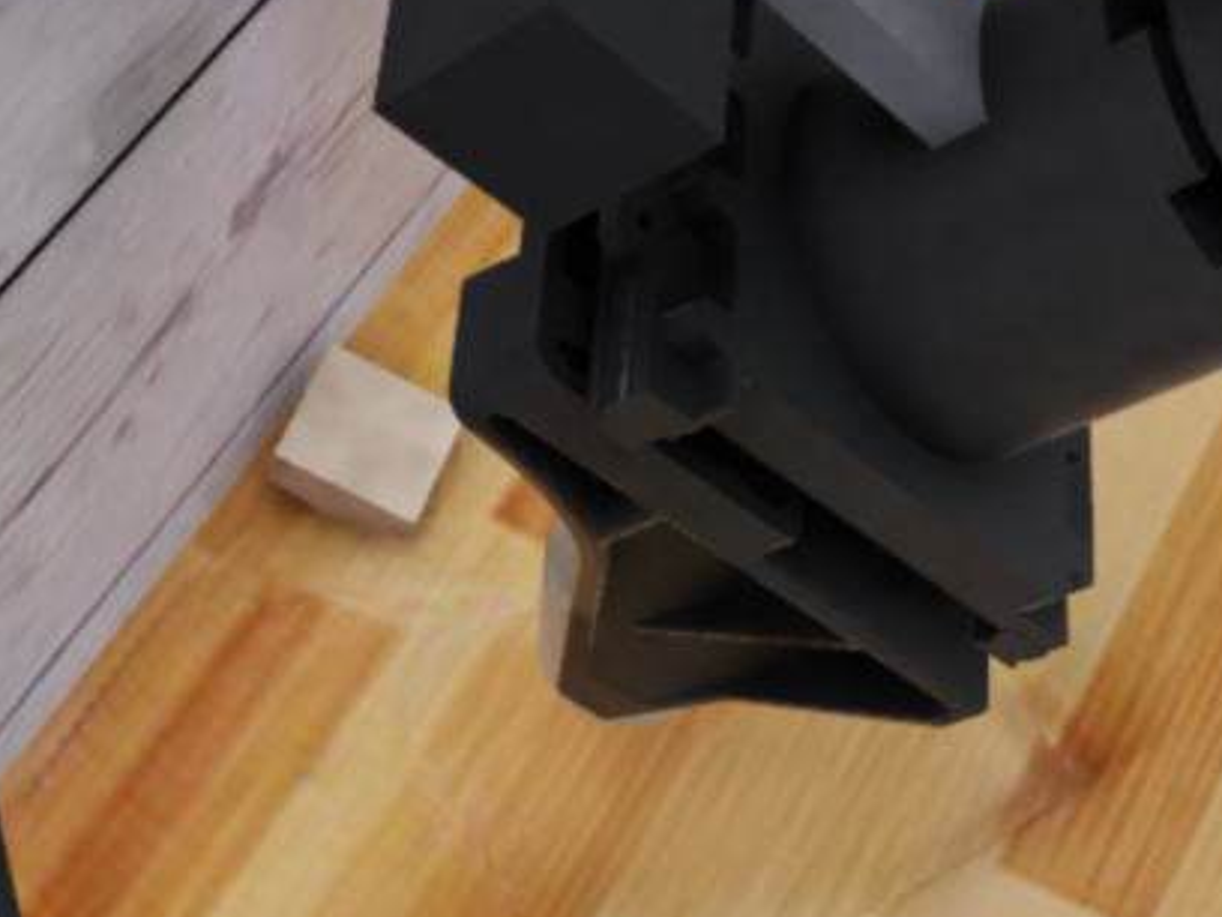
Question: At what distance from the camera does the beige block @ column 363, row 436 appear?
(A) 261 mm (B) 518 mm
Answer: B

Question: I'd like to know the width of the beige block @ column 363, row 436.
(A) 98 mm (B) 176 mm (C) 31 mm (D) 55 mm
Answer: C

